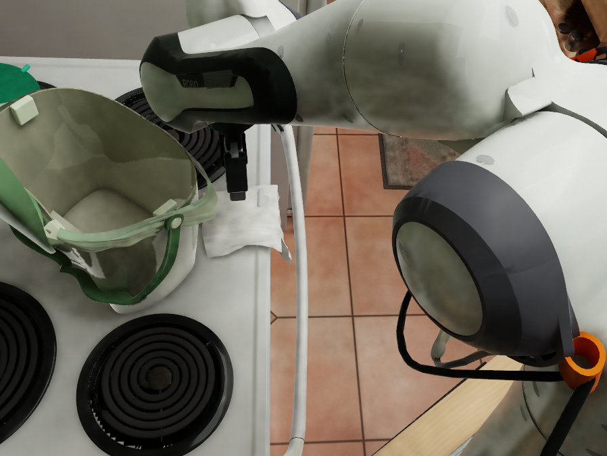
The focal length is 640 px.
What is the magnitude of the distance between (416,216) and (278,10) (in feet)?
1.27

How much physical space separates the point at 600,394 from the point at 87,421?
626 millimetres

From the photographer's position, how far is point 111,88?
110.5 centimetres

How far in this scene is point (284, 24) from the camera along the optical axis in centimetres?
63.4

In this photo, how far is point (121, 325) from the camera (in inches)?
33.86

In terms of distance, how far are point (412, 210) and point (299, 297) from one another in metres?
0.66

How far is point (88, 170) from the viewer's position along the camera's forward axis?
0.94 metres

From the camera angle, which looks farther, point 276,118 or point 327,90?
point 276,118

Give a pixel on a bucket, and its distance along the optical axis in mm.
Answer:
(136, 195), 953 mm

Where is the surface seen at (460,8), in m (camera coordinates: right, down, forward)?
(0.087, -0.122, 0.349)

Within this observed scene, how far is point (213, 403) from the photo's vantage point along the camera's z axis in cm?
82.0

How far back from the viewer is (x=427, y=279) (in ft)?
1.08

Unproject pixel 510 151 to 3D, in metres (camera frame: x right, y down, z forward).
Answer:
(0.108, -0.040, 0.329)

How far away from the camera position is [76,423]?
2.595 feet

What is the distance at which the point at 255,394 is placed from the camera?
2.682ft

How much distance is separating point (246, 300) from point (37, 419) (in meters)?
0.29

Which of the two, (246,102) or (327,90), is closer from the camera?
(327,90)
